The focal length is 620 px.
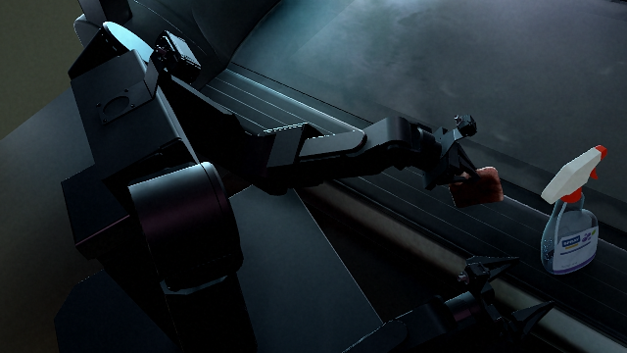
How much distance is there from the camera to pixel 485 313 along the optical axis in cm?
93.0

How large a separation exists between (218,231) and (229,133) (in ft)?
1.566

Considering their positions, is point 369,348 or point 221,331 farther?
point 369,348

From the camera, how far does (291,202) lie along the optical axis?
140.2 cm

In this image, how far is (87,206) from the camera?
927 millimetres

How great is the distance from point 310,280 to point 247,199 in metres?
0.293

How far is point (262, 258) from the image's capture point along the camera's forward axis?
1.320 meters

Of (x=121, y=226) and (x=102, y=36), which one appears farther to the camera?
(x=102, y=36)

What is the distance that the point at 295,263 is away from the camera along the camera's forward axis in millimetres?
1287

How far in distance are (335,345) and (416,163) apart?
1.202ft

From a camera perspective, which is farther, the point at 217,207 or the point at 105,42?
the point at 105,42

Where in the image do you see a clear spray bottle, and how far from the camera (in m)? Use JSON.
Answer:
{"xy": [568, 231], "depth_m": 0.971}

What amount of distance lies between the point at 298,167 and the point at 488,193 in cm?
35.5

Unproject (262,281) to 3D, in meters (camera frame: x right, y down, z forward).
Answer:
(-0.106, 0.217, 1.280)

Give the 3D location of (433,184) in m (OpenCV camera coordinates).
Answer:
(0.206, 0.014, 1.068)

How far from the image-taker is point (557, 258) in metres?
1.011

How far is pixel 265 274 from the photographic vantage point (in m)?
1.291

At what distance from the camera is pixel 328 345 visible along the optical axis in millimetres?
1142
